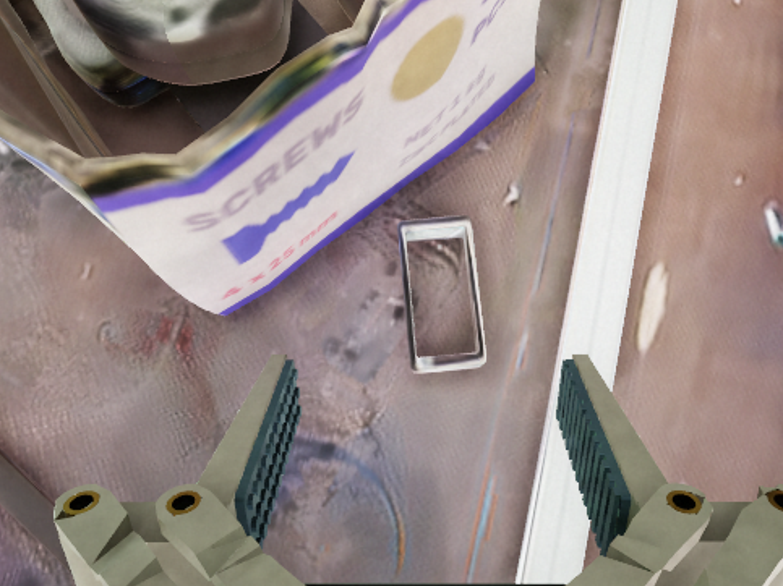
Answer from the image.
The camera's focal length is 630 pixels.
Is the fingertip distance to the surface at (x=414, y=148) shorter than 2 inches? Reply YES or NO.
NO
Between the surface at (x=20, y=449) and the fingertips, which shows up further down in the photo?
the surface at (x=20, y=449)
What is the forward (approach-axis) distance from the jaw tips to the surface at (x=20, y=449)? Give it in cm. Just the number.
2.4
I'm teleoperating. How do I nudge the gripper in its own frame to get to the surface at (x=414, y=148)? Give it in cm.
left by 0.5; up by 5.1; forward by 5.9
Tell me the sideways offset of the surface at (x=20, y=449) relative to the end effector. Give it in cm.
left by 14.8
